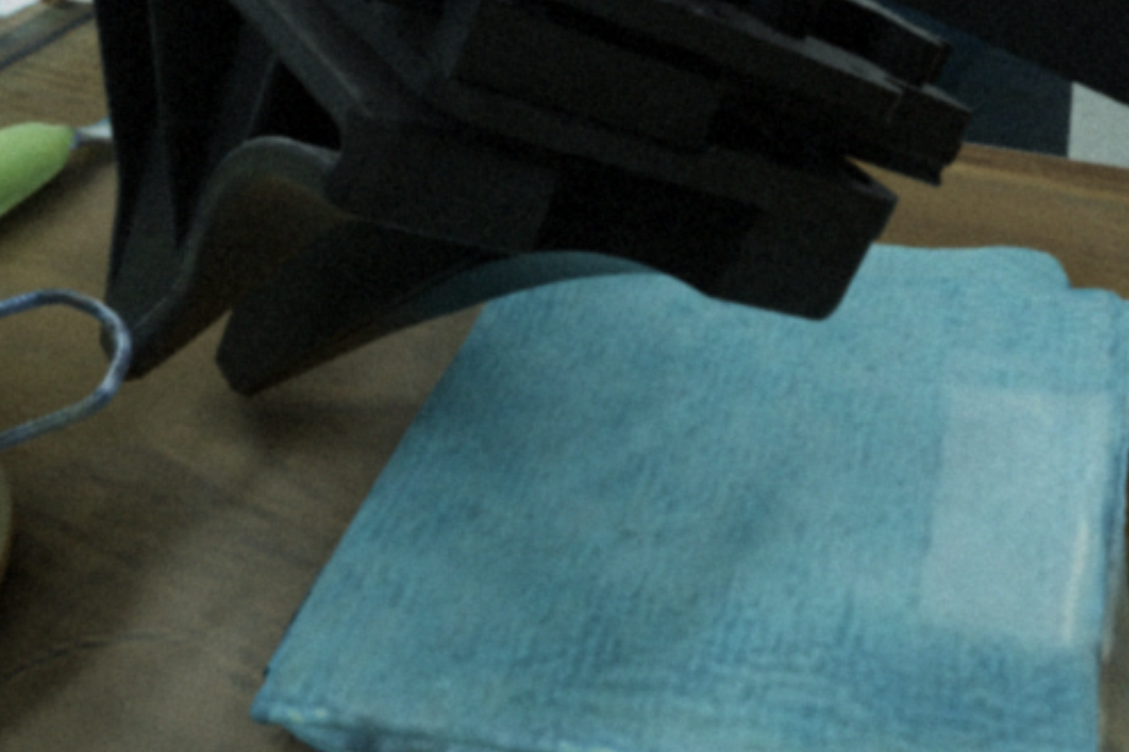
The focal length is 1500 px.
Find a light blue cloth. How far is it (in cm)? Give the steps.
Location: (753, 505)
Opposite edges: (389, 458), (1128, 576)
Span in the image = √((1128 - 389)² + (576 - 458)²) = 748 px
Real span ≈ 10.8 cm
Distance from the camera = focal length · real span / span in the image = 1500 · 10.8 / 748 = 21.7 cm
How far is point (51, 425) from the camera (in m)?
0.207
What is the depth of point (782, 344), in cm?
24.1
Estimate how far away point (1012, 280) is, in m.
0.257
